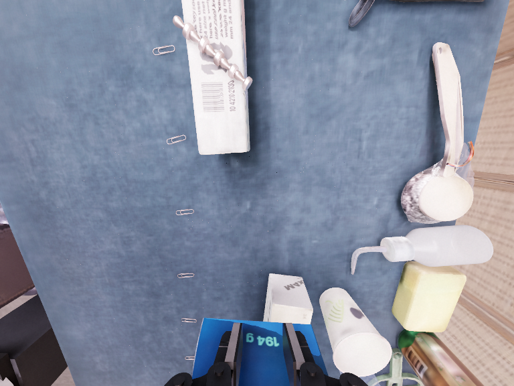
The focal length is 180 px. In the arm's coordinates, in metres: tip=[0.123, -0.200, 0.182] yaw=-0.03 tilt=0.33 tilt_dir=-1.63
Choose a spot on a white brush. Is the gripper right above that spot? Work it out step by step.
White brush: at (423, 202)
Going straight down, the gripper lands at: (260, 237)
Offset right in the image ≈ 0.209 m
Offset up in the image ≈ 0.068 m
Image right, in the arm's axes = (cos(yaw), sin(yaw)) = (cos(-0.03), sin(-0.03)) = (1.000, -0.030)
Image up, in the arm's axes = (-sin(yaw), cos(yaw)) = (0.030, 1.000)
Move = offset right × image right + offset up × image up = 0.209 × (1.000, -0.030) + 0.068 × (0.030, 1.000) = (0.211, 0.062) m
Target = tip + move = (0.123, -0.200) + (0.211, 0.062) = (0.334, -0.138) m
Distance to move = √(0.211² + 0.062²) = 0.220 m
Lined up (within 0.02 m)? 0.220 ≥ 0.02, so no
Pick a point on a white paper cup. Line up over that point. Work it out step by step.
White paper cup: at (361, 351)
Going straight down, the gripper lands at: (260, 237)
Offset right in the image ≈ 0.145 m
Offset up in the image ≈ -0.148 m
Image right, in the arm's axes = (cos(yaw), sin(yaw)) = (cos(-0.03), sin(-0.03)) = (1.000, -0.030)
Image up, in the arm's axes = (-sin(yaw), cos(yaw)) = (0.030, 1.000)
Move = offset right × image right + offset up × image up = 0.145 × (1.000, -0.030) + (-0.148) × (0.030, 1.000) = (0.141, -0.152) m
Target = tip + move = (0.123, -0.200) + (0.141, -0.152) = (0.264, -0.352) m
Distance to move = √(0.141² + (-0.152)²) = 0.207 m
Lined up to begin with (within 0.02 m)? 0.207 ≥ 0.02, so no
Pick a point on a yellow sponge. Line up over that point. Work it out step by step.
Yellow sponge: at (415, 298)
Going straight down, the gripper lands at: (260, 237)
Offset right in the image ≈ 0.235 m
Offset up in the image ≈ -0.085 m
Image right, in the arm's axes = (cos(yaw), sin(yaw)) = (cos(-0.03), sin(-0.03)) = (1.000, -0.030)
Image up, in the arm's axes = (-sin(yaw), cos(yaw)) = (0.030, 1.000)
Move = offset right × image right + offset up × image up = 0.235 × (1.000, -0.030) + (-0.085) × (0.030, 1.000) = (0.232, -0.092) m
Target = tip + move = (0.123, -0.200) + (0.232, -0.092) = (0.355, -0.292) m
Distance to move = √(0.232² + (-0.092)²) = 0.250 m
Lined up to begin with (within 0.02 m)? 0.250 ≥ 0.02, so no
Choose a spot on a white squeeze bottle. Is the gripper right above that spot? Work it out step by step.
White squeeze bottle: at (466, 252)
Going straight down, the gripper lands at: (260, 237)
Offset right in the image ≈ 0.263 m
Offset up in the image ≈ 0.006 m, after correcting for the viewing angle (in raw pixels, the point is below the landing spot)
Image right, in the arm's axes = (cos(yaw), sin(yaw)) = (cos(-0.03), sin(-0.03)) = (1.000, -0.030)
Image up, in the arm's axes = (-sin(yaw), cos(yaw)) = (0.030, 1.000)
Move = offset right × image right + offset up × image up = 0.263 × (1.000, -0.030) + 0.006 × (0.030, 1.000) = (0.263, -0.002) m
Target = tip + move = (0.123, -0.200) + (0.263, -0.002) = (0.386, -0.202) m
Distance to move = √(0.263² + (-0.002)²) = 0.263 m
Lined up (within 0.02 m)? 0.263 ≥ 0.02, so no
